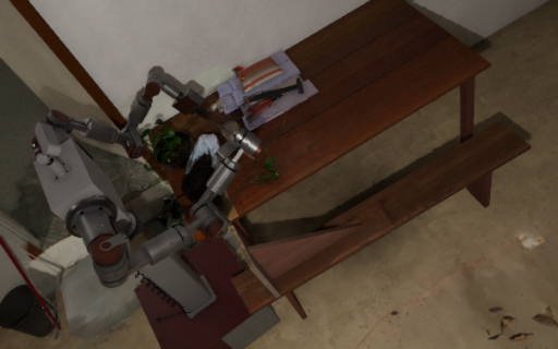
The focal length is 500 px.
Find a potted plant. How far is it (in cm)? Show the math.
Location: (180, 149)
Opposite edges: (159, 162), (171, 128)
Span in the image = sqrt((171 - 159)^2 + (162 - 128)^2) = 36 px
Actual span ≈ 17.9 cm
Distance = focal length * actual span / span in the image = 500 * 17.9 / 36 = 248.6 cm
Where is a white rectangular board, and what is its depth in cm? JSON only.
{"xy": [253, 123], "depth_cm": 257.6}
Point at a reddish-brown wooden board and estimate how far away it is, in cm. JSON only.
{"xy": [283, 253], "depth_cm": 234.5}
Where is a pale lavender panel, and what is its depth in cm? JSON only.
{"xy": [286, 65], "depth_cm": 273.9}
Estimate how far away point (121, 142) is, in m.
2.372
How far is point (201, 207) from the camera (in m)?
1.872
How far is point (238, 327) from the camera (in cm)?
256.4
